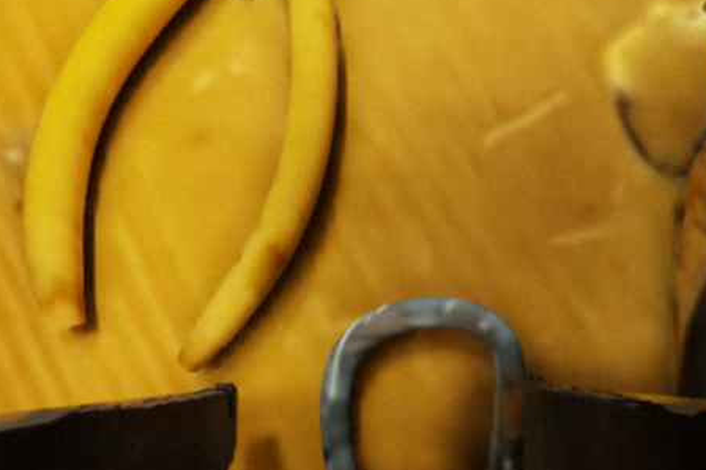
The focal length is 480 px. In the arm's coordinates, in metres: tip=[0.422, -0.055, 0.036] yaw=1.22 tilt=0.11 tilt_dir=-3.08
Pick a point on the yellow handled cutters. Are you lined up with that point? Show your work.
Yellow handled cutters: at (70, 104)
Where the gripper would land: (383, 395)
Gap right in the image ≈ -0.052 m
Gap up in the image ≈ 0.050 m
Image right, in the arm's axes = (cos(yaw), sin(yaw)) = (cos(1.22), sin(1.22)) = (0.344, 0.939)
Image up, in the arm's axes = (-sin(yaw), cos(yaw)) = (-0.939, 0.344)
Move = gap right × image right + gap up × image up = -0.052 × (0.344, 0.939) + 0.050 × (-0.939, 0.344) = (-0.065, -0.032) m
Goal = tip + move = (0.422, -0.055) + (-0.065, -0.032) = (0.357, -0.087) m
Distance to move = √((-0.065)² + (-0.032)²) = 0.072 m
Lined up (within 0.02 m)? 0.072 ≥ 0.02, so no
